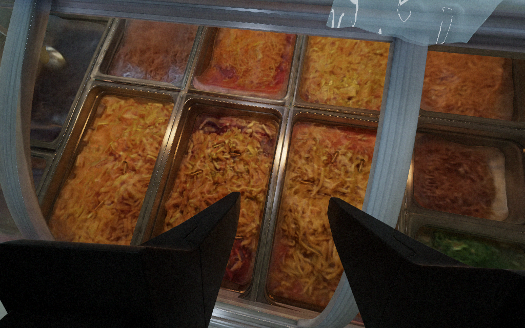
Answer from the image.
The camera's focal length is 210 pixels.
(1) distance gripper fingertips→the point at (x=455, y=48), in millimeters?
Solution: 219 mm.
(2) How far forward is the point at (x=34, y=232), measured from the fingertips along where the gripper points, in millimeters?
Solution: 100 mm.
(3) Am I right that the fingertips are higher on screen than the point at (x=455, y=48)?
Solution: No.
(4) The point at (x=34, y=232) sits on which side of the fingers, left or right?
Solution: Left.
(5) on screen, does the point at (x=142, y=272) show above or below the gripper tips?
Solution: Below.
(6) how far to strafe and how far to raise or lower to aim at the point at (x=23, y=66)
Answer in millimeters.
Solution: 262 mm to the left, 78 mm up.
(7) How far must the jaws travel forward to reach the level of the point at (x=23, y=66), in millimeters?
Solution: 130 mm.
